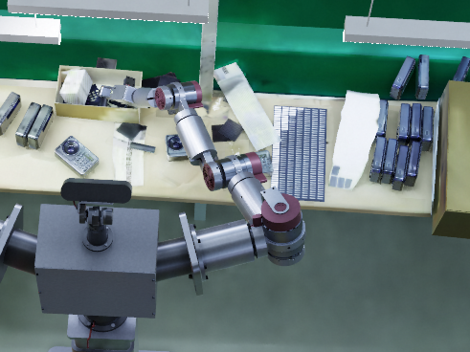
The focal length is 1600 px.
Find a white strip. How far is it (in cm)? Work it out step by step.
Pixel: (345, 172)
Edge pixels: (346, 189), (365, 93)
Span in pixels = sqrt((365 - 346)^2 + (189 - 93)^2) = 98 px
Physical span ≈ 27.9 cm
Distance from the camera = focal length * physical span / span in pixels = 1600 * 27.9 / 98 = 455.5 cm
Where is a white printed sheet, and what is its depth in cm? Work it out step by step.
Pixel: (134, 162)
Edge pixels: (112, 153), (143, 155)
Span in pixels = sqrt((143 - 112)^2 + (155 - 153)^2) = 31 px
Physical span ≈ 8.5 cm
Distance from the camera = focal length * physical span / span in pixels = 1600 * 8.5 / 31 = 438.7 cm
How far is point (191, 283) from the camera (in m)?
5.052
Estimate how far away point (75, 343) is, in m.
4.108
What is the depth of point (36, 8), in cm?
364.3
